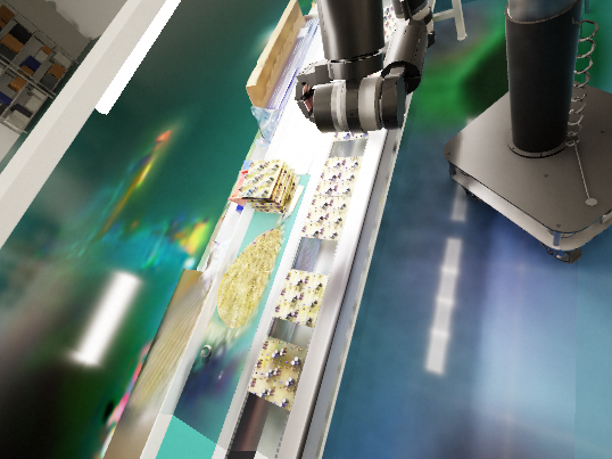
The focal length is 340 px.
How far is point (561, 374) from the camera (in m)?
1.256
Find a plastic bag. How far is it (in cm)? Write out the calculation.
Pixel: (265, 123)
Edge pixels: (264, 146), (267, 109)
Apparent size = sqrt((267 - 264)^2 + (146 - 109)^2) = 37 px
Physical size ≈ 15.6 cm
Depth = focal length * physical size / apparent size = 340 * 15.6 / 37 = 143.4 cm
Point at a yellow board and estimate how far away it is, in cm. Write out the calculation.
Pixel: (289, 306)
Edge pixels: (292, 322), (307, 272)
Apparent size = sqrt((307 - 292)^2 + (322 - 272)^2) = 52 px
Physical size ≈ 15.2 cm
Depth = focal length * physical size / apparent size = 340 * 15.2 / 52 = 99.4 cm
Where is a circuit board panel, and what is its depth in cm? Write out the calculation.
Pixel: (314, 223)
Edge pixels: (319, 238), (331, 197)
Apparent size = sqrt((331 - 319)^2 + (238 - 197)^2) = 43 px
Physical size ≈ 14.0 cm
Depth = focal length * physical size / apparent size = 340 * 14.0 / 43 = 110.7 cm
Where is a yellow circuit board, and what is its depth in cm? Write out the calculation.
Pixel: (347, 172)
Edge pixels: (332, 195), (343, 157)
Apparent size = sqrt((343 - 332)^2 + (195 - 157)^2) = 40 px
Physical size ≈ 13.9 cm
Depth = focal length * physical size / apparent size = 340 * 13.9 / 40 = 118.2 cm
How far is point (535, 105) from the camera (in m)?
1.094
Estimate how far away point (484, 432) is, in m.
1.289
